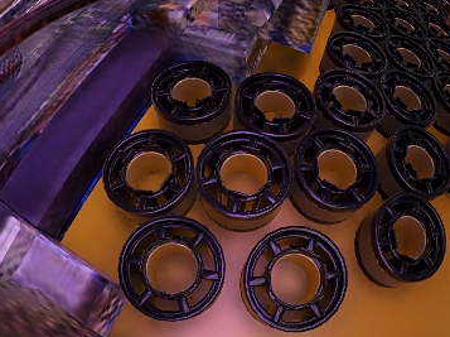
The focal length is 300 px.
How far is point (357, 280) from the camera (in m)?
0.075
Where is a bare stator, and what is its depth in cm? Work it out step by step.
Location: (175, 87)
Edges: (152, 102), (230, 102)
Span in pixels = 230 - 152 = 78 px
Real span ≈ 2.4 cm
Distance = focal length * real span / span in pixels = 300 * 2.4 / 78 = 9.2 cm
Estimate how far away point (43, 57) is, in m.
0.123
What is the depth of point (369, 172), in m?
0.075
